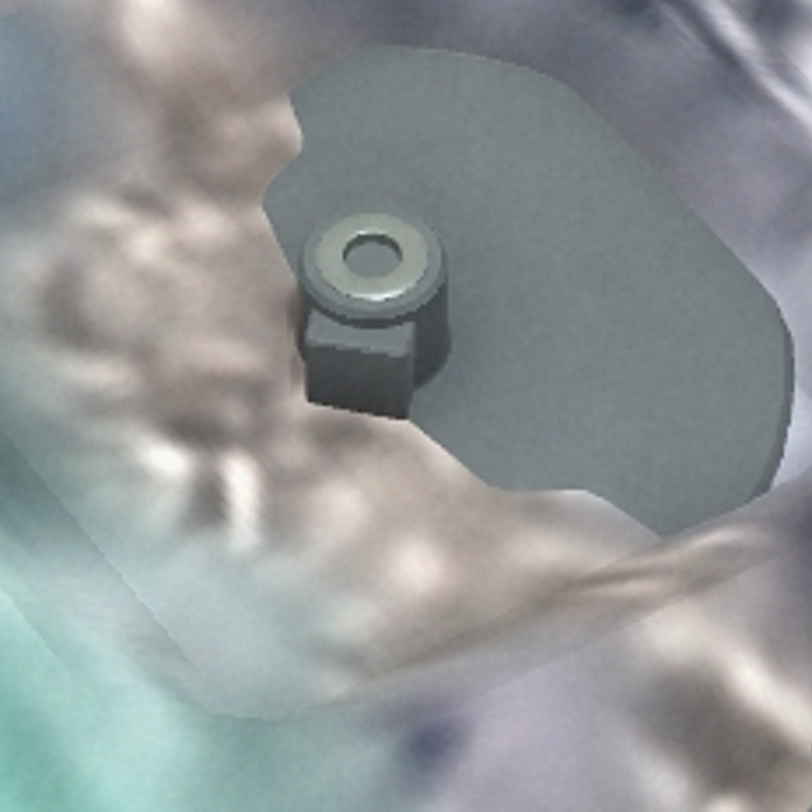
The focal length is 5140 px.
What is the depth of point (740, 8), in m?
0.42
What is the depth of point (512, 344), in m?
0.39
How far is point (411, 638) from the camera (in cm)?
36.7
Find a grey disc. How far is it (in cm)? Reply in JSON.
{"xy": [561, 316], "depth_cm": 38.9}
